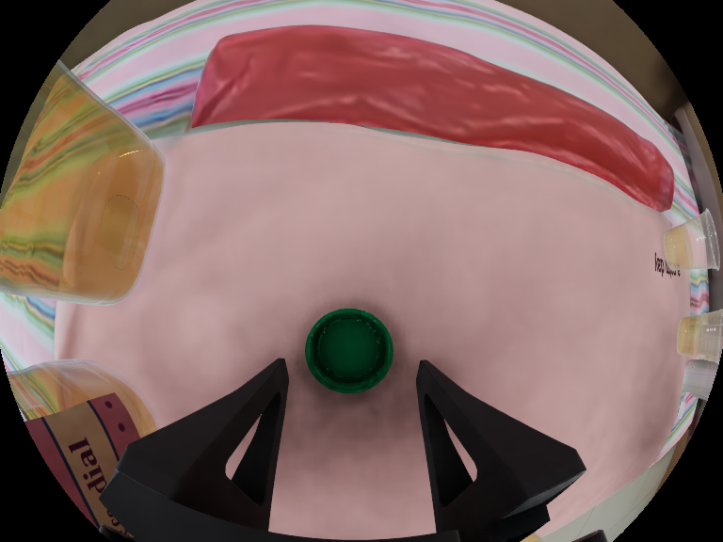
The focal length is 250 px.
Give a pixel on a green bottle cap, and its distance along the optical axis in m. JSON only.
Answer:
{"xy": [340, 349], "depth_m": 0.119}

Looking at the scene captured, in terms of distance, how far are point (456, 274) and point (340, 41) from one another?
0.583 ft

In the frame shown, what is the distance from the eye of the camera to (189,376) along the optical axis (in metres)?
0.113

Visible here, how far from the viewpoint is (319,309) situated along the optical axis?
0.400 ft

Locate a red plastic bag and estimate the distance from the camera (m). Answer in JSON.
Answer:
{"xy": [466, 111], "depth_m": 0.137}

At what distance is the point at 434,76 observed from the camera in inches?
5.31

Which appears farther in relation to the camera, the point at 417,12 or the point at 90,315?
the point at 417,12

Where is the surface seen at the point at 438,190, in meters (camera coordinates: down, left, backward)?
(-0.045, -0.043, -0.135)

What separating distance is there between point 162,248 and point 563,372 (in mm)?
273

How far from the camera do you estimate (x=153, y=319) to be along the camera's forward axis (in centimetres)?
11.6

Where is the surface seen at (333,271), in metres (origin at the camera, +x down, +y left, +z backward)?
(0.000, 0.014, -0.125)

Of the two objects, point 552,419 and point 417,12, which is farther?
point 417,12

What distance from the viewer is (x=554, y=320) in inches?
5.14

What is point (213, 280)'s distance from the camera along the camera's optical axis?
0.396ft

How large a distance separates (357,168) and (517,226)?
10.3cm

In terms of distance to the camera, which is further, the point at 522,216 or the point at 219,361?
the point at 522,216

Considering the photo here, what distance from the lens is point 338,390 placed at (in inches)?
4.20

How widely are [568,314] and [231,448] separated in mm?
194

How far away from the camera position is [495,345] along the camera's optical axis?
126mm
